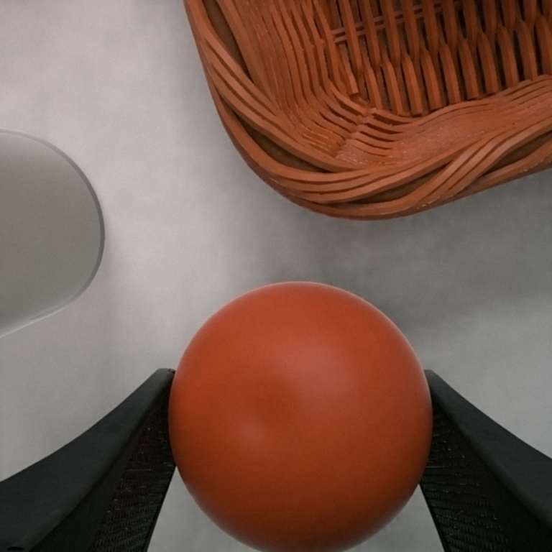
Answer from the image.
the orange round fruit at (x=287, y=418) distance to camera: 9 centimetres
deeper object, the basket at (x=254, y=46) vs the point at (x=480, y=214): the point at (x=480, y=214)
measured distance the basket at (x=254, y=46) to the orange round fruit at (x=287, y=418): 7 centimetres
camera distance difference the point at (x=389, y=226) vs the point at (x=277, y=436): 7 centimetres
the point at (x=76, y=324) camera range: 16 centimetres
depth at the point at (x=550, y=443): 17 centimetres
